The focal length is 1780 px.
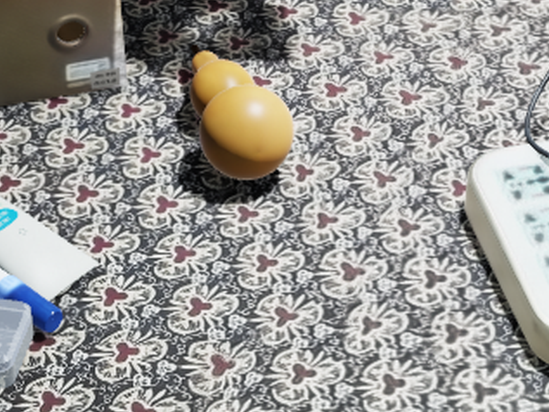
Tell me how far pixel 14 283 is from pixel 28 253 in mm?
29

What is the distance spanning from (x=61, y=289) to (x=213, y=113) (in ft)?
0.47

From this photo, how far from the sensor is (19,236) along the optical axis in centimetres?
103.3

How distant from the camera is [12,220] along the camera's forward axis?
104.0 centimetres

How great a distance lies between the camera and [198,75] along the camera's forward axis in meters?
1.12

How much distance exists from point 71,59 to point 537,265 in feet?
1.11

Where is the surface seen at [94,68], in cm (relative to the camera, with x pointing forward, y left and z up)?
(115.5, 11.6, 8.9)

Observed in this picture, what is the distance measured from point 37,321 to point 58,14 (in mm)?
225

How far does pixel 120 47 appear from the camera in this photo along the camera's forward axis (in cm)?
115.0

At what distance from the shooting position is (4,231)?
103.3 centimetres

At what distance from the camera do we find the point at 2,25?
3.644 feet

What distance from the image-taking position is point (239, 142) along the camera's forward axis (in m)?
1.06

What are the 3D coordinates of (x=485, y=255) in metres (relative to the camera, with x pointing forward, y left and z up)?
(1.048, -0.124, -0.029)

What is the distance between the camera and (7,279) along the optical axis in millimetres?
1005
